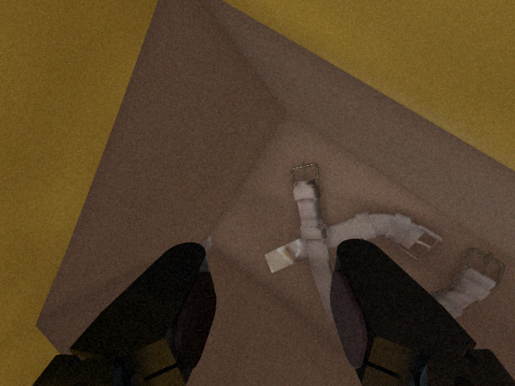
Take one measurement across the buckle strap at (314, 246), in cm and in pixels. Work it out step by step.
True size ≈ 13.3 cm
Edges: (303, 162), (321, 298)
Size in pixels = √((321 − 303)² + (298 − 162)²) = 137 px
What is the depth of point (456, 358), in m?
0.067
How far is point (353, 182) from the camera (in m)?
0.208
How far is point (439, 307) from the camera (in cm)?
8.2
